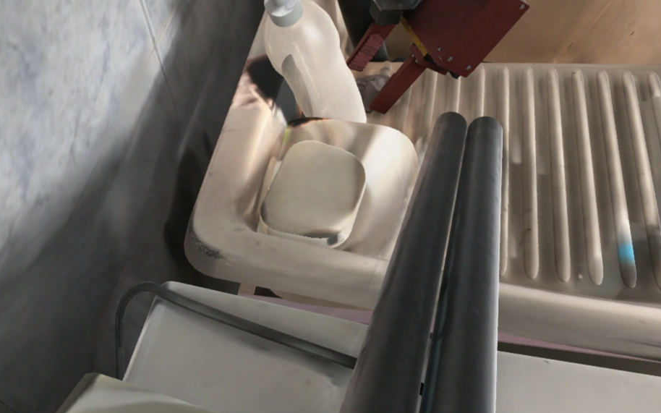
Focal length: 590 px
The distance from the camera to the black power cord at pixel (120, 351) is 0.404 m.
Relative to the camera, the spot at (206, 229) sits at a depth of 0.408 m.
In camera coordinates, the soap bar at pixel (328, 206) has a depth of 0.446 m.
